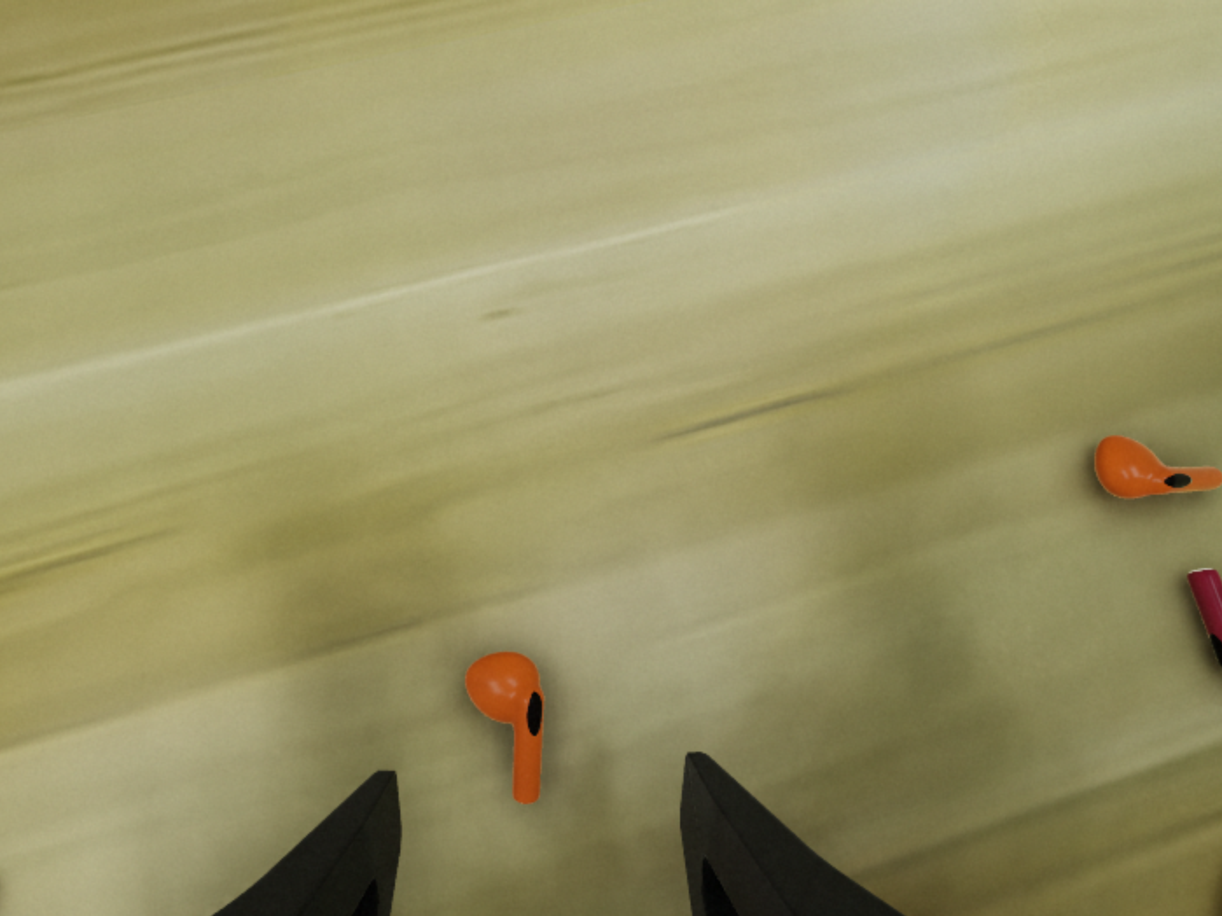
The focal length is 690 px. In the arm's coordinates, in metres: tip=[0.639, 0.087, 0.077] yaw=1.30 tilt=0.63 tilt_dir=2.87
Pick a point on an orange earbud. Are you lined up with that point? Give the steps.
Orange earbud: pixel (493, 686)
Where the gripper would land, going straight down: (541, 760)
Offset right in the image ≈ -0.011 m
Offset up in the image ≈ 0.017 m
Image right, in the arm's axes = (cos(yaw), sin(yaw)) = (cos(1.30), sin(1.30)) = (0.267, 0.964)
Image up, in the arm's axes = (-sin(yaw), cos(yaw)) = (-0.964, 0.267)
Move = offset right × image right + offset up × image up = -0.011 × (0.267, 0.964) + 0.017 × (-0.964, 0.267) = (-0.019, -0.006) m
Goal = tip + move = (0.639, 0.087) + (-0.019, -0.006) = (0.620, 0.081) m
Length of the move = √((-0.019)² + (-0.006)²) = 0.01992 m
Lined up (within 0.02 m)? 0.01992 < 0.02, so yes
